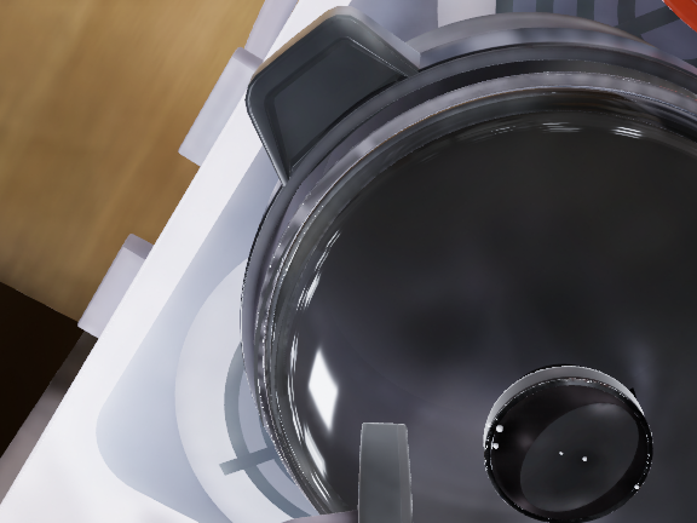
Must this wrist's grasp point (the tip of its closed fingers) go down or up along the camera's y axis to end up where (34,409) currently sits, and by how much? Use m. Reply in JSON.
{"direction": "down", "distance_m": 0.093}

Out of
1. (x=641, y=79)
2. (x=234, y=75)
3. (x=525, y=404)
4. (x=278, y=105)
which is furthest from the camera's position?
(x=234, y=75)

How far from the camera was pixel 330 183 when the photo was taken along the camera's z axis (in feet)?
0.657

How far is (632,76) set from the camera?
0.802ft

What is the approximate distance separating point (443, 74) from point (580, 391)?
0.205 ft

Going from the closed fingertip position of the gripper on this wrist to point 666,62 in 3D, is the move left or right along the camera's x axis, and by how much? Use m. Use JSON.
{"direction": "right", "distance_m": 0.024}

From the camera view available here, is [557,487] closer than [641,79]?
Yes

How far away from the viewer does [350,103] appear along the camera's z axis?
19.9 centimetres

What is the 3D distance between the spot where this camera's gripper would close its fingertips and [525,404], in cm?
1.6

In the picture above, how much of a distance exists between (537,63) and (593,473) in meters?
0.105

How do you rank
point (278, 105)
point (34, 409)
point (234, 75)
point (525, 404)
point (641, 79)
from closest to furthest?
point (525, 404)
point (278, 105)
point (641, 79)
point (234, 75)
point (34, 409)

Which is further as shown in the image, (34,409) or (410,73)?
(34,409)

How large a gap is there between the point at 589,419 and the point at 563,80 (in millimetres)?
61

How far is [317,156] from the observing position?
0.199 metres

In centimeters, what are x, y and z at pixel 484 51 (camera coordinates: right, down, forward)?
(2.5, -3.9, 19.1)

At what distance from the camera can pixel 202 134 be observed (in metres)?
0.318

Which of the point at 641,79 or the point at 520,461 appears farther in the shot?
the point at 641,79

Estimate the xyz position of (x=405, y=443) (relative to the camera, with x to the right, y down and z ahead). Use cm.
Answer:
(0.9, 2.7, 15.4)

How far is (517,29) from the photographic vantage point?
7.94 inches

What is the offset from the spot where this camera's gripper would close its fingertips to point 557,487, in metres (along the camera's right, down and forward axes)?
(0.002, 0.004, 0.016)

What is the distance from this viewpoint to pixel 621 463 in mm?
182

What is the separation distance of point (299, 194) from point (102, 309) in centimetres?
11.7

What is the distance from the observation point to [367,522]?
0.430ft

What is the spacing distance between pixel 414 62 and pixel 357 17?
0.044 ft

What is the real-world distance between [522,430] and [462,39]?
0.251ft

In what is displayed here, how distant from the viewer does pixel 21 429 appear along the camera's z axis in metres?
0.893

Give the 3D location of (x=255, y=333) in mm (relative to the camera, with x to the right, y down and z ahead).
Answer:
(-18, 14, 206)
